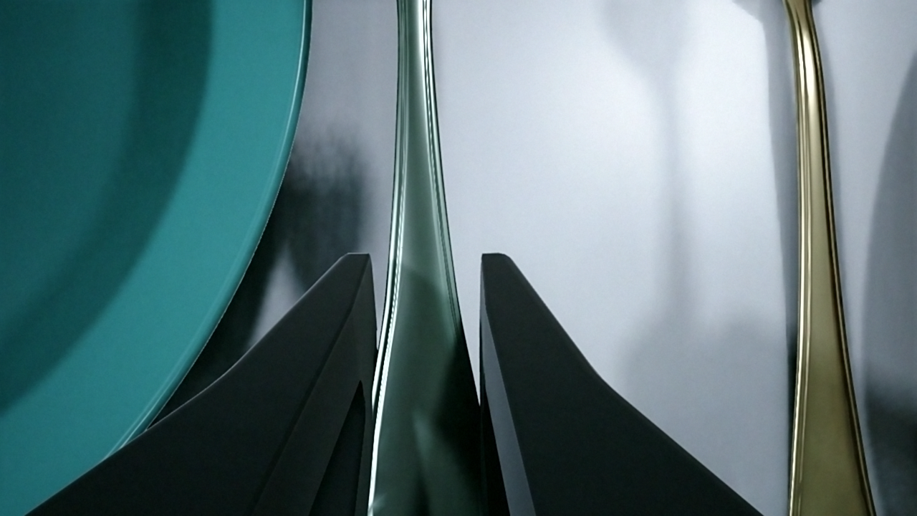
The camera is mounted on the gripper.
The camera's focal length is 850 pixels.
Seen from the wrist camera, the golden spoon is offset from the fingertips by 0.07 metres to the right.
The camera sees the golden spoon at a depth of 0.16 metres.
